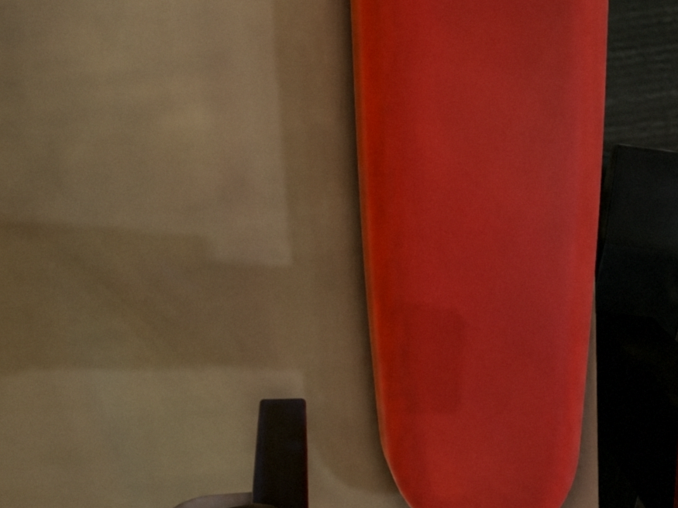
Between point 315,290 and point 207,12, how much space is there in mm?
60

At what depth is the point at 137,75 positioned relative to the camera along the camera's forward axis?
198 mm

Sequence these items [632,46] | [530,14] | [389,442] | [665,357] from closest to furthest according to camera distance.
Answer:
[530,14], [389,442], [665,357], [632,46]

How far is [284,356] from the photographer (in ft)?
0.70

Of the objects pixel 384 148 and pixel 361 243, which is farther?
pixel 361 243

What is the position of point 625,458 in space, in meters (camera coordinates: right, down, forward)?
(0.204, 0.146, 0.746)

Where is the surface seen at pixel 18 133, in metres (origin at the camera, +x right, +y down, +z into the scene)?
(-0.064, -0.024, 0.200)

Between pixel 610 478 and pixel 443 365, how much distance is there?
76.3 centimetres

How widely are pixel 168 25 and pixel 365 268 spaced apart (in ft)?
0.20

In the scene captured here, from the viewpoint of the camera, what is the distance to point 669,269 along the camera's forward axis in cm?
85.7

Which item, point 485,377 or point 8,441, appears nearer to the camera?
point 485,377

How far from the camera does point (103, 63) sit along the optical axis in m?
0.20

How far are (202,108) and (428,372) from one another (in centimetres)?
6.7

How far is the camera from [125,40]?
0.20 metres

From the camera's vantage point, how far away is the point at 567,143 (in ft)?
0.60

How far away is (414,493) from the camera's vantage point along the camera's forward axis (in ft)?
0.67

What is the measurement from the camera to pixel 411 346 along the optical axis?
19.5 centimetres

